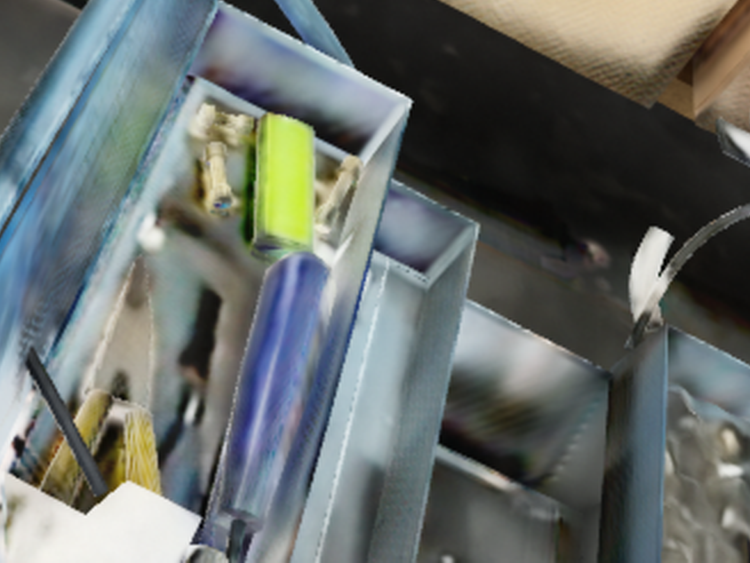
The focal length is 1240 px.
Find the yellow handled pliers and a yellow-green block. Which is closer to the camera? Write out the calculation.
Yellow handled pliers: at (106, 385), depth ≈ 45.3 cm
Yellow-green block: at (284, 209), depth ≈ 54.0 cm
Compare the depths: 45.3 < 54.0
Closer: yellow handled pliers
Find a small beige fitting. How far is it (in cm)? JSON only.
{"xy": [332, 204], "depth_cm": 56.0}
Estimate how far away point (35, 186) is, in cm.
33.7
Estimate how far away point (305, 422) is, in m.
0.466
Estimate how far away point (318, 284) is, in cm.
50.0
